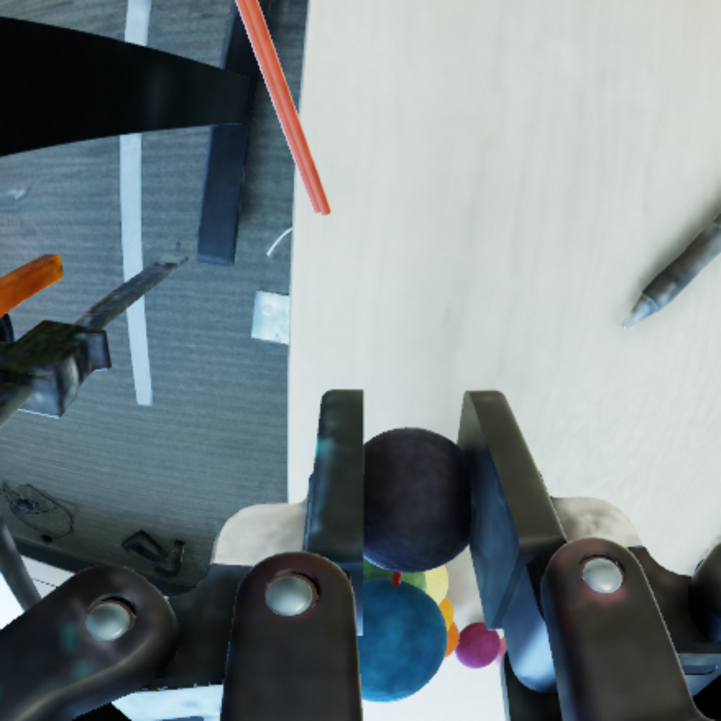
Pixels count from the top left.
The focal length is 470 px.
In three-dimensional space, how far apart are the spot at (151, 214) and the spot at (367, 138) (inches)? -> 34.5
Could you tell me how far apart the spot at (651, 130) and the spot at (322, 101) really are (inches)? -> 4.0
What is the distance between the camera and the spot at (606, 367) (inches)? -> 6.1
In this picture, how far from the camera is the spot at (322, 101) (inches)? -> 4.5
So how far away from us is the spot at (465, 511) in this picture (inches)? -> 2.9
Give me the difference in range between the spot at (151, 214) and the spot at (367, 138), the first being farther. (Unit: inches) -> 28.8
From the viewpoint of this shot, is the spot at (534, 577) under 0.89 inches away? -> no
